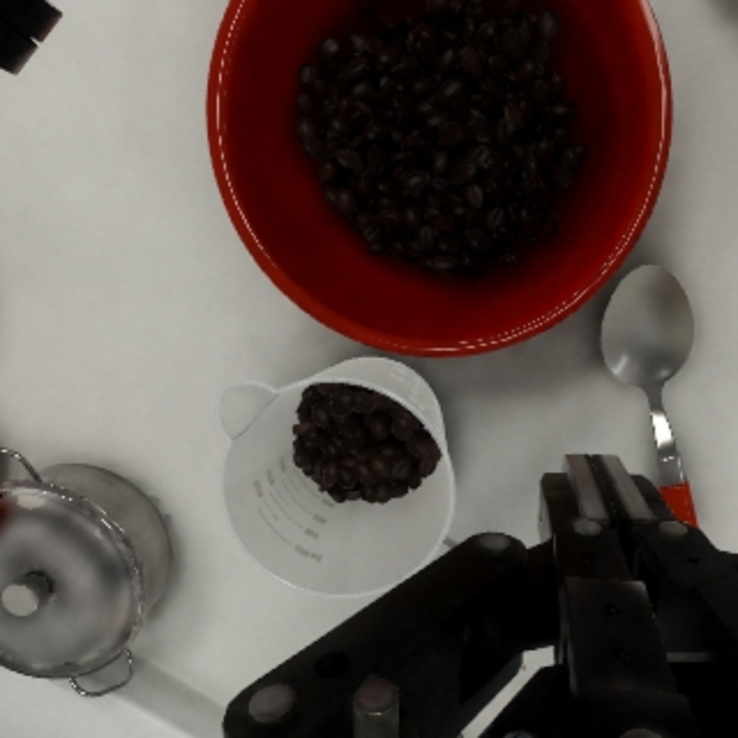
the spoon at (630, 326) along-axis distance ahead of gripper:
12.5 centimeters.
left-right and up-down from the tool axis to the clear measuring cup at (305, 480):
Left 10.4 centimeters, down 4.8 centimeters.
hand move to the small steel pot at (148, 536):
Left 18.1 centimeters, down 7.9 centimeters, forward 11.3 centimeters.
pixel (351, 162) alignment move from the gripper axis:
Left 7.6 centimeters, up 8.8 centimeters.
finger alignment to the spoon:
Right 4.2 centimeters, up 1.9 centimeters.
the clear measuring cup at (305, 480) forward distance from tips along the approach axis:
10.8 centimeters.
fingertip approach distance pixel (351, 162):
10.5 centimeters.
